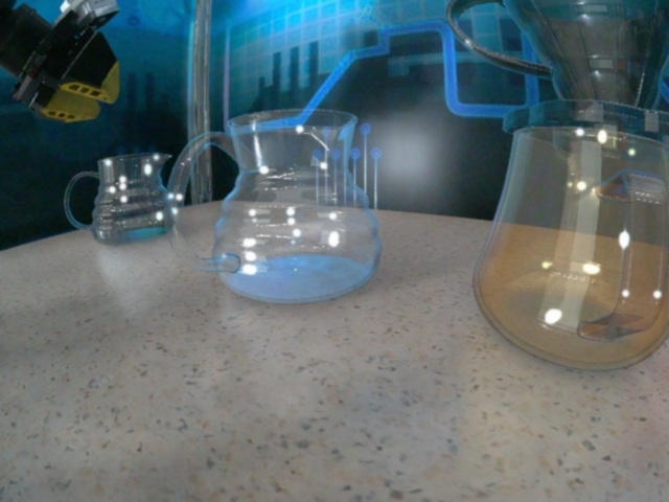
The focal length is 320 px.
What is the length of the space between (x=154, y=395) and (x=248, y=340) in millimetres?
48

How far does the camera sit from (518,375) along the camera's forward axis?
0.319 feet

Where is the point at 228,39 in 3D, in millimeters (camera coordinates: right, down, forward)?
(-236, -471, 579)

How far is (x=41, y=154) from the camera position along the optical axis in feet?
1.246

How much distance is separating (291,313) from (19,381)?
0.136 m

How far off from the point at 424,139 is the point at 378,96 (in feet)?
0.328

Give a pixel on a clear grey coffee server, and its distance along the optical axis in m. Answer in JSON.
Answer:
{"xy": [115, 209], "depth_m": 0.279}

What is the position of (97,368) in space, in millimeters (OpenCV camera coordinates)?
(-96, 48, 99)

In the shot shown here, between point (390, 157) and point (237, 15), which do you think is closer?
point (390, 157)

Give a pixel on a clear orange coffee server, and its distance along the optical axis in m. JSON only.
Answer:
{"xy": [609, 233], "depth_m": 0.075}

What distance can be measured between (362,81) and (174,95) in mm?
435

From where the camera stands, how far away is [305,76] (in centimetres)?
50.6

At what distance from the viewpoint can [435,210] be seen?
447 millimetres

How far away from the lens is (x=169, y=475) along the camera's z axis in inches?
2.40

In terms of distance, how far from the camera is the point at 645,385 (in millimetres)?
73

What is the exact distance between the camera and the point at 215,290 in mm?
183

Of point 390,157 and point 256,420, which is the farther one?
point 390,157

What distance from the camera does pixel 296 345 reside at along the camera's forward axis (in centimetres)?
12.7

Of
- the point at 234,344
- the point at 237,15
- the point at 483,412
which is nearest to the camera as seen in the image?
the point at 483,412
